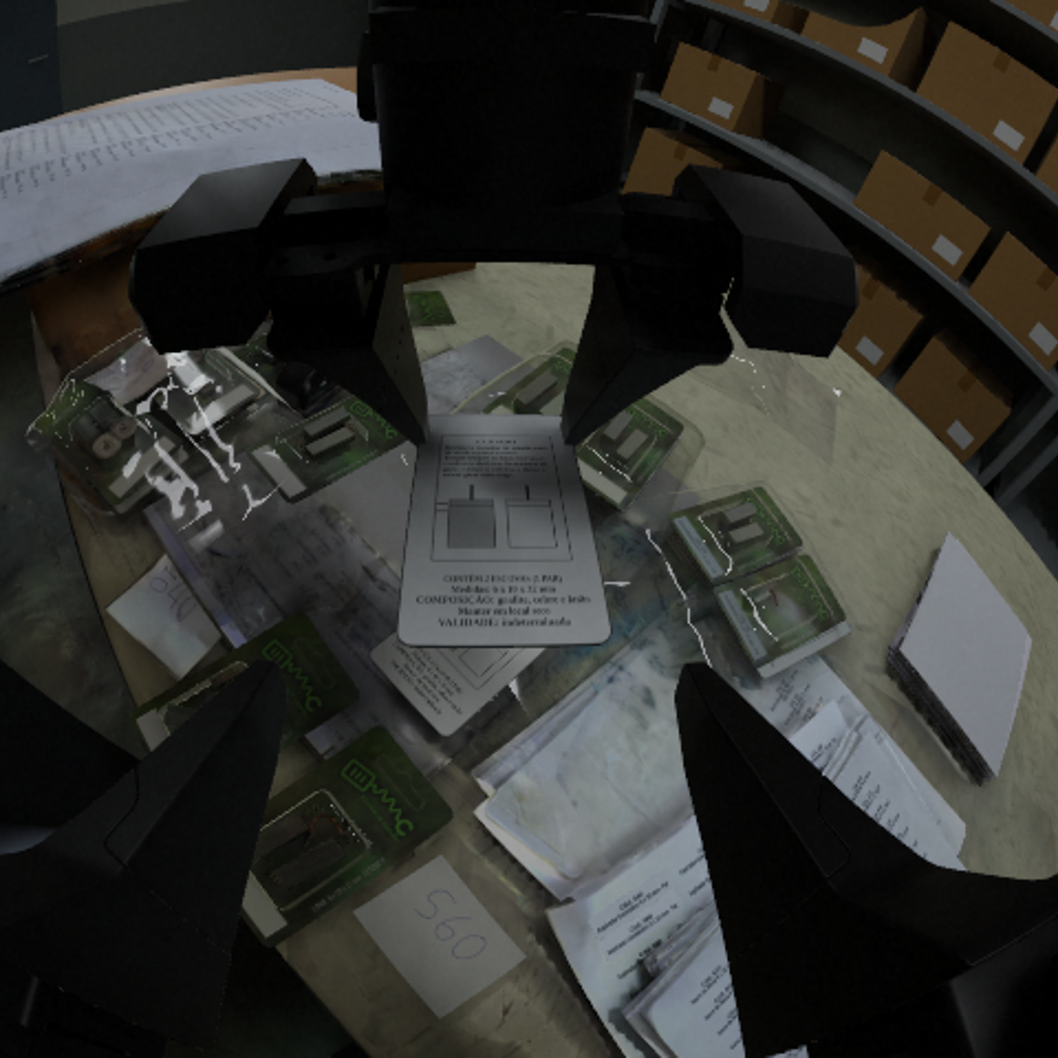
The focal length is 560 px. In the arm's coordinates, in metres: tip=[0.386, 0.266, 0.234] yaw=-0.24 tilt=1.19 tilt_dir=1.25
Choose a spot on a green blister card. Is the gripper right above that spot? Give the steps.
Green blister card: pixel (331, 840)
Where the gripper would land: (415, 800)
Offset right in the picture ≈ -0.035 m
Offset up in the picture ≈ -0.023 m
Picture right, in the arm's axes = (cos(yaw), sin(yaw)) = (cos(-0.24), sin(-0.24)) = (0.971, -0.238)
Picture up, in the arm's axes = (-sin(yaw), cos(yaw)) = (0.238, 0.971)
Move = offset right × picture right + offset up × picture up = -0.035 × (0.971, -0.238) + (-0.023) × (0.238, 0.971) = (-0.039, -0.014) m
Goal = tip + move = (0.386, 0.266) + (-0.039, -0.014) = (0.347, 0.252) m
Distance to move = √((-0.039)² + (-0.014)²) = 0.041 m
Lined up (within 0.02 m)? 0.041 ≥ 0.02, so no
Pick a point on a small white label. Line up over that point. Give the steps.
Small white label: pixel (413, 931)
Where the gripper would land: (415, 800)
Offset right in the picture ≈ 0.001 m
Offset up in the picture ≈ -0.060 m
Picture right, in the arm's axes = (cos(yaw), sin(yaw)) = (cos(-0.24), sin(-0.24)) = (0.971, -0.238)
Picture up, in the arm's axes = (-sin(yaw), cos(yaw)) = (0.238, 0.971)
Move = offset right × picture right + offset up × picture up = 0.001 × (0.971, -0.238) + (-0.060) × (0.238, 0.971) = (-0.013, -0.058) m
Goal = tip + move = (0.386, 0.266) + (-0.013, -0.058) = (0.373, 0.208) m
Distance to move = √((-0.013)² + (-0.058)²) = 0.059 m
Lined up to begin with (within 0.02 m)? 0.059 ≥ 0.02, so no
